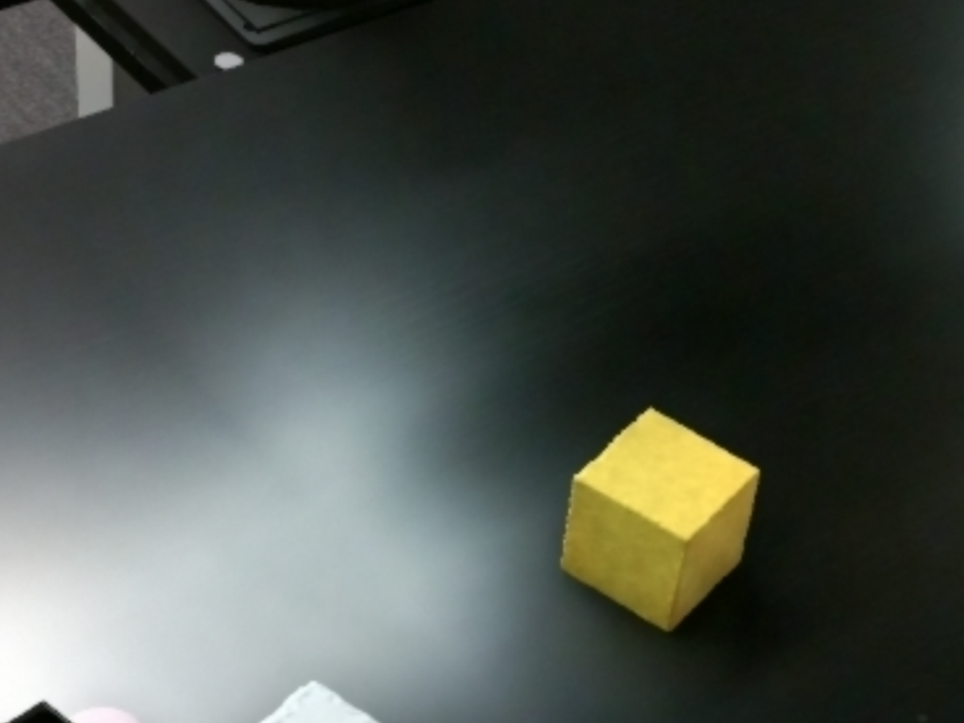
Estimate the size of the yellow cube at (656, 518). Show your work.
True span ≈ 4.7 cm
Edges: (610, 596), (704, 440)
Span in the image = √((704 - 610)² + (596 - 440)²) = 182 px
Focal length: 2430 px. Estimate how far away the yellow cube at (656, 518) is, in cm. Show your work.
Depth = focal length × true span / span in the image = 2430 × 4.7 / 182 = 62.8 cm
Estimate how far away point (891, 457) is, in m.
0.69
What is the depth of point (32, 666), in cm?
58.6
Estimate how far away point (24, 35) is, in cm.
198.1
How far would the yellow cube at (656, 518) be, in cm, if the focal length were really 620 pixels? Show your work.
Depth = focal length × true span / span in the image = 620 × 4.7 / 182 = 16.0 cm
